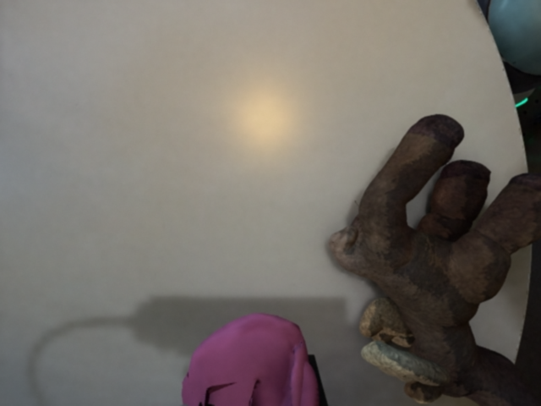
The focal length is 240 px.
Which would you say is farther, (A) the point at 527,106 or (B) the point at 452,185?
(A) the point at 527,106

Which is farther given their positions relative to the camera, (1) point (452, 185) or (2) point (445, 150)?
(1) point (452, 185)

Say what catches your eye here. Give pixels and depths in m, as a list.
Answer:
- brown plush toy (454, 276): 0.155 m

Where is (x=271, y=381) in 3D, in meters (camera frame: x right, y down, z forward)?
(0.001, 0.075, 0.101)

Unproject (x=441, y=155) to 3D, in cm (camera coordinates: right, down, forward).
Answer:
(10.9, -3.0, 15.2)

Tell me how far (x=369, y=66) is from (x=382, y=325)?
0.215 m

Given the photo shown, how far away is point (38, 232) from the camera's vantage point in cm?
20.8

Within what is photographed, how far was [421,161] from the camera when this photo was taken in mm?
154

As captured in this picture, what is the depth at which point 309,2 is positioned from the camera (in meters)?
0.198

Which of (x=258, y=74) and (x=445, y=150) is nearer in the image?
(x=445, y=150)

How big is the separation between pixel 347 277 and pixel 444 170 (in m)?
0.121

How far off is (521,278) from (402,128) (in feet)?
0.568

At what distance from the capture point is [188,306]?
0.213 meters

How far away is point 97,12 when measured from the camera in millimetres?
197

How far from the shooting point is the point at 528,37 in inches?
7.96

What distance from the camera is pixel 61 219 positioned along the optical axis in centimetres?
20.7

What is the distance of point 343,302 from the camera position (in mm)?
214
